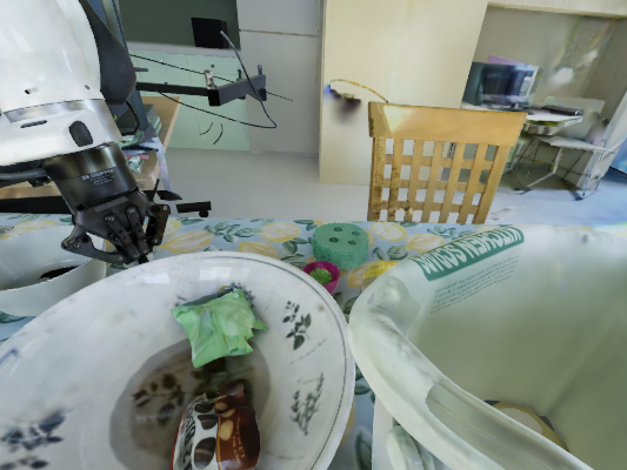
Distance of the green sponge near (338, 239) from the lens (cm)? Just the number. 52.3
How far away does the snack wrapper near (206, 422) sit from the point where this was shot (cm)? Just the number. 26.7
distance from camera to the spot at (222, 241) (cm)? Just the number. 57.7
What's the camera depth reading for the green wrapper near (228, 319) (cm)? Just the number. 36.5
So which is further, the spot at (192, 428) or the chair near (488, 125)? chair near (488, 125)
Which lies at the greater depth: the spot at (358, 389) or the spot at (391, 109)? spot at (391, 109)
